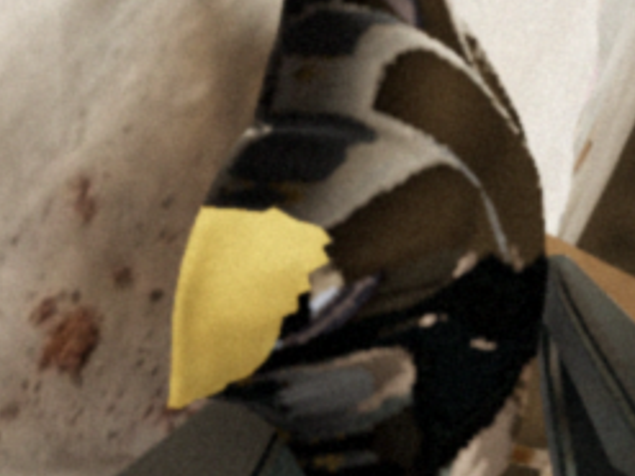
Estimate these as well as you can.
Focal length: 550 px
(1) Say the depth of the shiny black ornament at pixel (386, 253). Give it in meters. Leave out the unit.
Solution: 0.040
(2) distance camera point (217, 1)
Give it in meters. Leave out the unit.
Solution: 0.104
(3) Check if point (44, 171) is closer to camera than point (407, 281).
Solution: No
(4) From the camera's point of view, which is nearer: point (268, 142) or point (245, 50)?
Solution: point (268, 142)
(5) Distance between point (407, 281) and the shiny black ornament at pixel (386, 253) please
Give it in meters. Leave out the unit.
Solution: 0.003
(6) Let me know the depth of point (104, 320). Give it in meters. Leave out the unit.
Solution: 0.133
